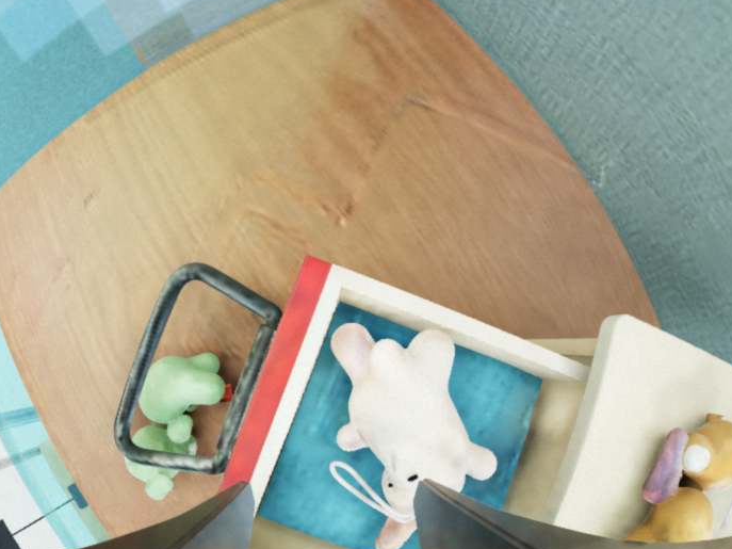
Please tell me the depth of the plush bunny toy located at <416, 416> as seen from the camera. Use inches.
Depth: 5.0 in.
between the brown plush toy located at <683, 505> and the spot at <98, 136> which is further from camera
The farther one is the spot at <98, 136>.
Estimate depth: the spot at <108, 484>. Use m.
Close to 0.181 m.
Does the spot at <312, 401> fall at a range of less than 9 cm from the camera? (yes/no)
No
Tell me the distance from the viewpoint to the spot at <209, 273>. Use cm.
Roughly 16.4 cm from the viewpoint.
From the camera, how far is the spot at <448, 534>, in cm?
I'd say 7.0 cm.
